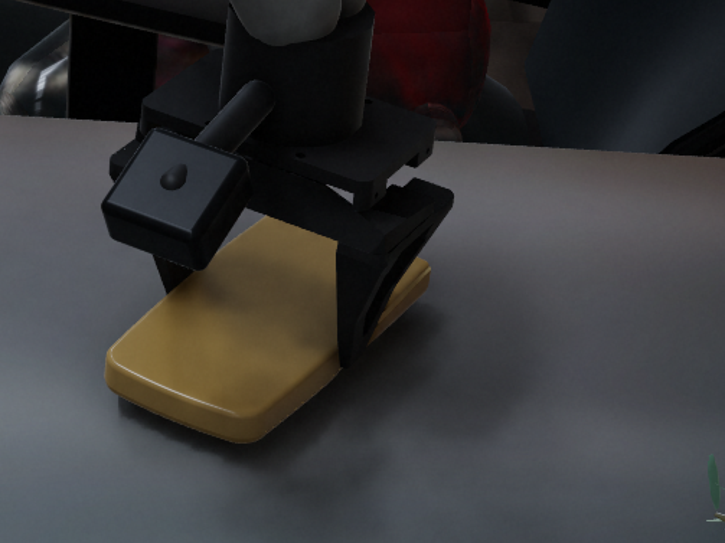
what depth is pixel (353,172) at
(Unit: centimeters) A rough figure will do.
About 101 centimeters.

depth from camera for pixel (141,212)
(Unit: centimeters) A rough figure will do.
About 96 centimeters.

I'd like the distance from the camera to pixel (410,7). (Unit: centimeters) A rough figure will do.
About 175 centimeters.

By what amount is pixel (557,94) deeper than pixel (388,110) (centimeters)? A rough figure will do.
About 91 centimeters.

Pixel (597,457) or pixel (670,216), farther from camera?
Pixel (670,216).

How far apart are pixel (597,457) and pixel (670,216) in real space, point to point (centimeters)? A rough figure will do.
About 21 centimeters.

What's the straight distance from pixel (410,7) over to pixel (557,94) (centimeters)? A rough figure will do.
About 25 centimeters.

